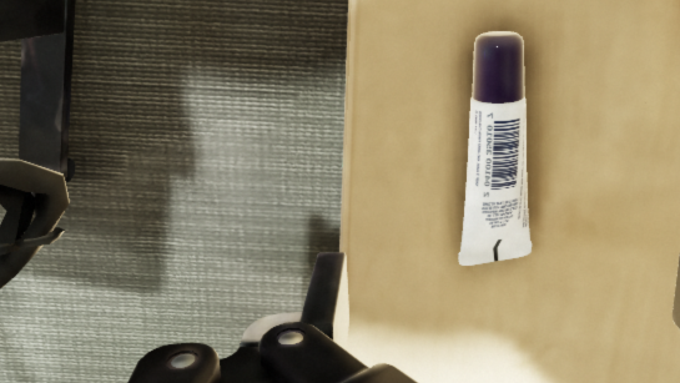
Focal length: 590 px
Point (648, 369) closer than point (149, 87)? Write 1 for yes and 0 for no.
1
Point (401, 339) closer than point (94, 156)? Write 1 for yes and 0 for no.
1
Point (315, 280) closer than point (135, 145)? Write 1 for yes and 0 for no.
1
